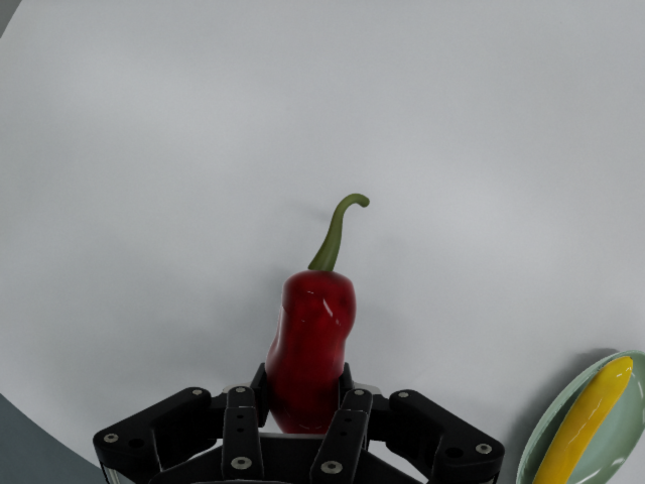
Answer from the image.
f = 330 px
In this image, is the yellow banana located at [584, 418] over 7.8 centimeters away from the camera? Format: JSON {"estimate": true}
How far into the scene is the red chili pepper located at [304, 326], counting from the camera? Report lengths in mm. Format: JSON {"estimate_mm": 142}
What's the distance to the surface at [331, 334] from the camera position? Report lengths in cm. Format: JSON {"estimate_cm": 14.3}
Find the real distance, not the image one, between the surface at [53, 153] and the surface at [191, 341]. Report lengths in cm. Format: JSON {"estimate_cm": 21.0}
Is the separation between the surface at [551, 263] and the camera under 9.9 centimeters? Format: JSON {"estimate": false}
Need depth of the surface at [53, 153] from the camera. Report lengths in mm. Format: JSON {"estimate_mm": 223}
